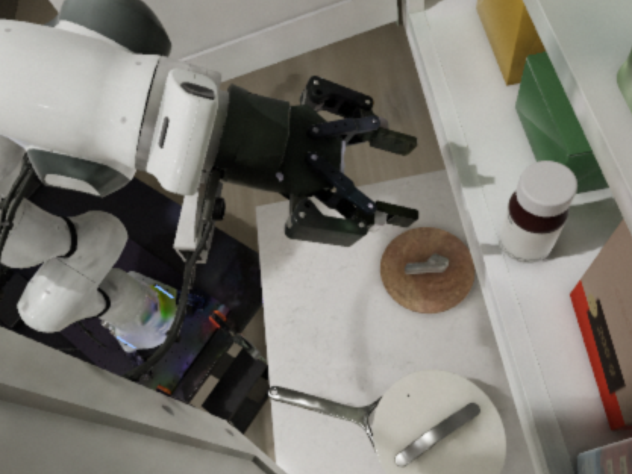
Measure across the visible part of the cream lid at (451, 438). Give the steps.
Actual size ≈ 20.2 cm
Endpoints: (373, 438), (506, 438)
Apparent size = 506 - 373 = 133 px
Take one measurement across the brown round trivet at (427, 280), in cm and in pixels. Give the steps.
Actual size ≈ 18.3 cm
Endpoints: (427, 227), (427, 313)
Apparent size = 313 - 227 = 86 px
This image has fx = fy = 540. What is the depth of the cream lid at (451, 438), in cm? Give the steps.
Depth = focal length × actual size / apparent size = 540 × 20.2 / 133 = 82.0 cm
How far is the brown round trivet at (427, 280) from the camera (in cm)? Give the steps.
Depth = focal length × actual size / apparent size = 540 × 18.3 / 86 = 114.9 cm
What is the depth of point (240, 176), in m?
0.404
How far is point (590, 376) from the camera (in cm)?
45.7
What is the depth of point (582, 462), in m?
0.415
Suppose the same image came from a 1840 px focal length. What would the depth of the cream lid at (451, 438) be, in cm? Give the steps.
Depth = focal length × actual size / apparent size = 1840 × 20.2 / 133 = 279.5 cm
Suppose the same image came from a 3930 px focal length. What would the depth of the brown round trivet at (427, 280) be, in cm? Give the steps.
Depth = focal length × actual size / apparent size = 3930 × 18.3 / 86 = 836.3 cm
